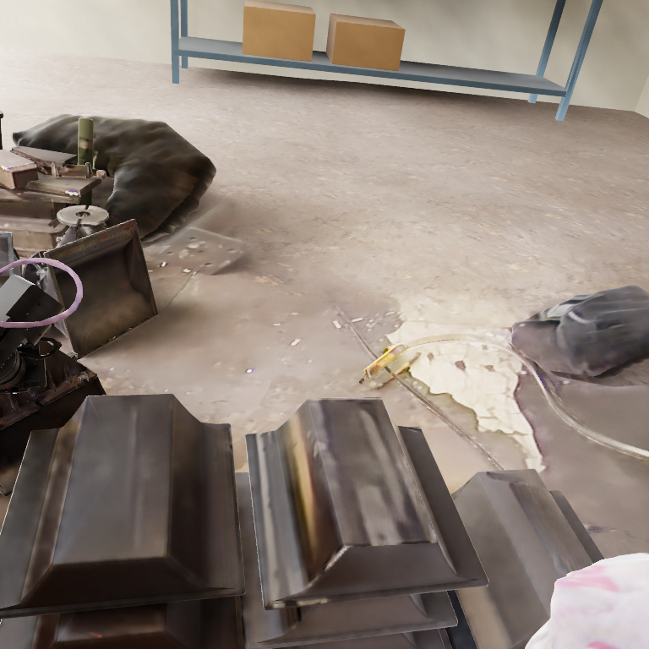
Estimate depth: the point at <311, 414>. Use cm.
Answer:
That's 70.7 cm.
From the viewpoint of this shot, is the point at <2, 335> under 40 cm away?
Answer:
No
Work out how far the point at <311, 414> is from the thin hose located at <507, 345>. Use cm.
Answer:
Around 81.5 cm, point to point.
Is the point at <639, 263> more remote from the camera than the thin hose located at <507, 345>?
Answer:
Yes
The point at <267, 520> and the point at <559, 515>: how much farther off is the second one (cm)?
Answer:
It's 15.6 cm farther away.
